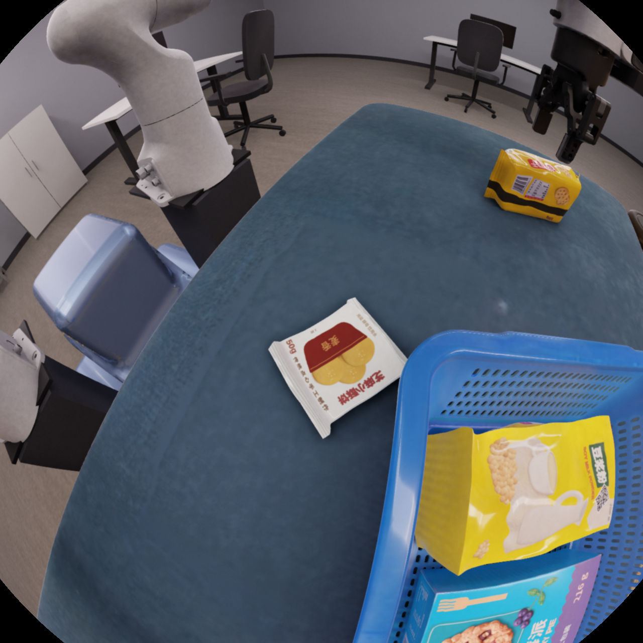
The blue basket at (442,365) and the white snack packet at (360,361): how much farther off is the second one? Round it. Reply in plain English.
Compared with the blue basket at (442,365), the white snack packet at (360,361) is farther from the lens by 8 cm.
What is the distance between the camera and the yellow biscuit pack at (550,195)? Round it. Reply in plain English.
As far as I can tell, the yellow biscuit pack at (550,195) is 28 cm from the camera.
Tell me the distance from the viewpoint to point (197,257). Round it. Reply in plain English.
Looking through the camera, point (197,257) is about 58 cm away.
What's the distance to point (155,412) from the camera position? Round it. Reply in plain English.
Seen from the camera, point (155,412) lies at a depth of 24 cm.
